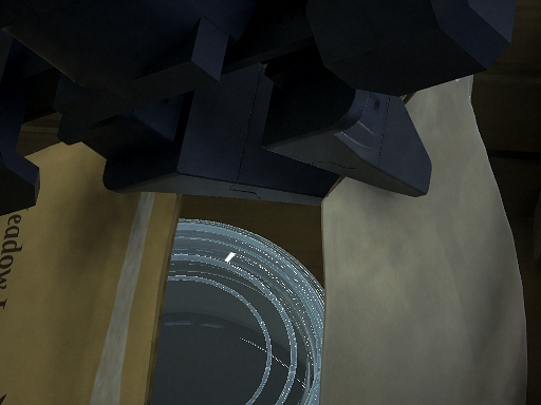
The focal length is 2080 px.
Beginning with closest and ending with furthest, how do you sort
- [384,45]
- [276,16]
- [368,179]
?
[384,45], [276,16], [368,179]

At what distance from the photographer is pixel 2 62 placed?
21.82 inches

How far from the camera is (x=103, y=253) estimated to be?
59.4cm

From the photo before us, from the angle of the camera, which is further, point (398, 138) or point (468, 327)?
point (468, 327)

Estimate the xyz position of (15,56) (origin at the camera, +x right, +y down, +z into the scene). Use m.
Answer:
(-0.068, -0.039, 0.556)

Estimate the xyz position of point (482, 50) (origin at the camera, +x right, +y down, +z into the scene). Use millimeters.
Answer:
(47, -34, 463)

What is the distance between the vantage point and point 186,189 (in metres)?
0.549

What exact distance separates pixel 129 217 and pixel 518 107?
0.566ft

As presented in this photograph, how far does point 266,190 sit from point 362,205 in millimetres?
27

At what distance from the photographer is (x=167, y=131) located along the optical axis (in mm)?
539

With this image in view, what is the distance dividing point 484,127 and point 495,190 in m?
0.093

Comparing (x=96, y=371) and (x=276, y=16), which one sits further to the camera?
(x=96, y=371)

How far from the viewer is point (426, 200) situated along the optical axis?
23.15 inches

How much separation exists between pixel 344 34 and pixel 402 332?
12.7 centimetres

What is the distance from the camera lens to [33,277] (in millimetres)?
608

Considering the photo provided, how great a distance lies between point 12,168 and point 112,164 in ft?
0.088

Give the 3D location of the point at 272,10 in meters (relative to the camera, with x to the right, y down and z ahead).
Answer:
(0.000, -0.047, 0.507)

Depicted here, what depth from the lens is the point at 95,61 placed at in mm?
497

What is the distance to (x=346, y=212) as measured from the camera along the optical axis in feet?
1.806

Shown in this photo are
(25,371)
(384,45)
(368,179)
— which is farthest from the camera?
(25,371)

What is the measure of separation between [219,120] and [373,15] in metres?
0.093

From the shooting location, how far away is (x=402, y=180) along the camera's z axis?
555mm

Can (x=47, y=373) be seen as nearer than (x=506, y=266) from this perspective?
Yes
